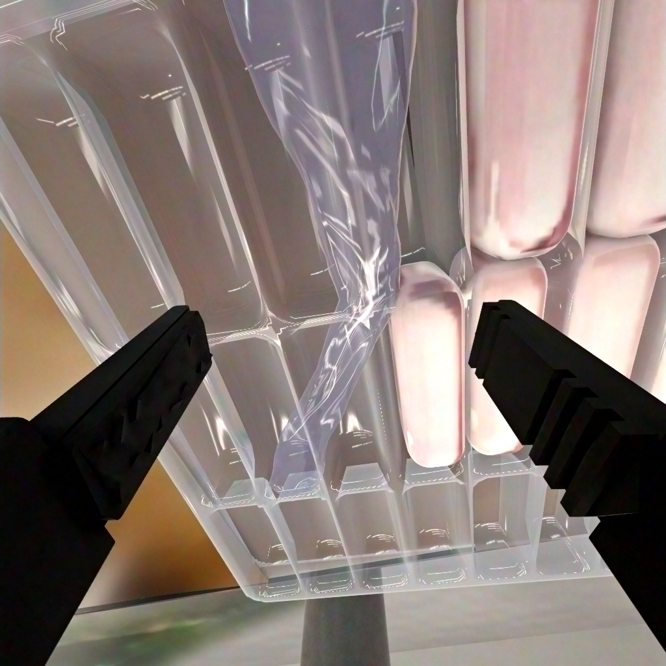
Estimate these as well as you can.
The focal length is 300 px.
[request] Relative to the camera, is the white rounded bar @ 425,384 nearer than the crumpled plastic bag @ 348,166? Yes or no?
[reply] no
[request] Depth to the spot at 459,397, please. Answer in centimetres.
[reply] 14.1
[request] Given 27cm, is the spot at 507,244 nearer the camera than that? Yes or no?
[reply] yes
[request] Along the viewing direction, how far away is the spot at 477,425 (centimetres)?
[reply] 15.0
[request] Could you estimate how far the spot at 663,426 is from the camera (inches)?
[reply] 1.4
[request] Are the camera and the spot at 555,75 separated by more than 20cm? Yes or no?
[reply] no
